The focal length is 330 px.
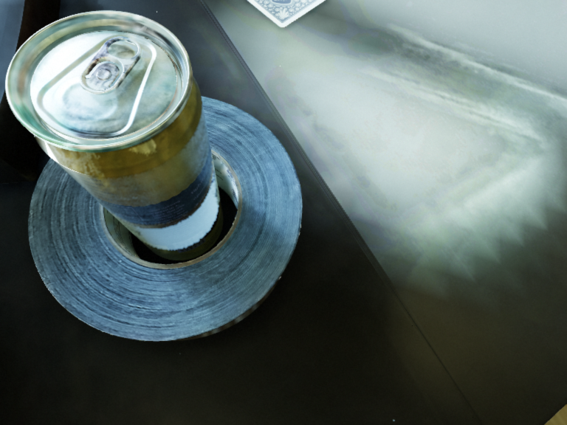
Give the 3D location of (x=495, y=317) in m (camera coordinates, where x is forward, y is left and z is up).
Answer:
(0.237, -0.153, -0.076)

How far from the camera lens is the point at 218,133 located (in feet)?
0.697

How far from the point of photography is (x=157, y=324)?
0.169 m

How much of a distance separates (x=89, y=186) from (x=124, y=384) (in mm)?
143

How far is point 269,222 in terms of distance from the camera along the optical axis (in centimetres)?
19.5

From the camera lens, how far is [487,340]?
231 mm

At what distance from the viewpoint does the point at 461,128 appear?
0.970 feet

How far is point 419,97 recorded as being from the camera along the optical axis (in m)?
0.304

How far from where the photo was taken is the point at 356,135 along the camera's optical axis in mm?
281

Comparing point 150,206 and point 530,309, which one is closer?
point 150,206

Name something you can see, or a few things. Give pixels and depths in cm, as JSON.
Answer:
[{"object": "tall can", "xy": [63, 81], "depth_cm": 10.4}, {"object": "tape roll", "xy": [60, 214], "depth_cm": 18.4}]

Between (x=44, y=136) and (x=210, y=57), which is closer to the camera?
(x=44, y=136)

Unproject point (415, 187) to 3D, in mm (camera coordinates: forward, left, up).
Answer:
(269, -108, 20)

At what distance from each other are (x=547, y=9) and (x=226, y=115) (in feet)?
1.314

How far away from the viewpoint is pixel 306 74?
29.9 cm

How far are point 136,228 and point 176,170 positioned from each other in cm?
5.6

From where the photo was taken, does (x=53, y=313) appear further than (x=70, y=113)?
Yes

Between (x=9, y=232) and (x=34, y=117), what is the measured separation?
0.563 feet
